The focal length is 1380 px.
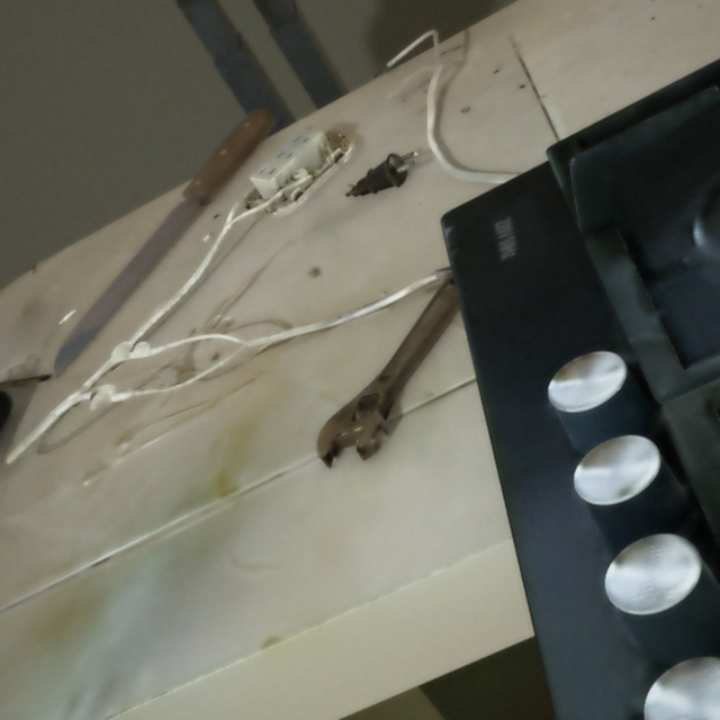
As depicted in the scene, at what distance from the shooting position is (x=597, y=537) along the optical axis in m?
0.601

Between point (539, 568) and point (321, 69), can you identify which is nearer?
point (539, 568)

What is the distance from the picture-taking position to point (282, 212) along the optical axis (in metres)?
1.122

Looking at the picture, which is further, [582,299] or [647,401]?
[582,299]

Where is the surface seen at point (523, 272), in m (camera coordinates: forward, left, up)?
(0.790, -0.093, 0.050)

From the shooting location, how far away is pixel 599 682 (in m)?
0.541

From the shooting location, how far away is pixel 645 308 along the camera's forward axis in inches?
27.05

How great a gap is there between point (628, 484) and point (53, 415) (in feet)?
1.713

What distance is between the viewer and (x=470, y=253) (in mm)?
835

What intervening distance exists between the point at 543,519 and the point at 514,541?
1.7 centimetres

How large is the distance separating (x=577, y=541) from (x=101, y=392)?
45.5 centimetres

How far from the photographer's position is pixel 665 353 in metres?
0.653

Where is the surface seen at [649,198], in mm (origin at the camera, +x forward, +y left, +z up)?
(782, -164, 91)

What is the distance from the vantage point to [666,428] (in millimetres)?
613

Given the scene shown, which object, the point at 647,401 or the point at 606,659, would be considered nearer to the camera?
the point at 606,659

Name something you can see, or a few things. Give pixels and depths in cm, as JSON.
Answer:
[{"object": "cream socket block", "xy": [271, 174], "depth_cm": 113.3}, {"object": "knife", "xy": [219, 160], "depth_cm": 123.7}, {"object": "adjustable wrench", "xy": [365, 425], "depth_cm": 83.0}, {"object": "white cord", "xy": [119, 354], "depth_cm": 97.4}]

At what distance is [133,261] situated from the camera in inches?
47.00

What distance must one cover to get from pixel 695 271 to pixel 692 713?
29.8cm
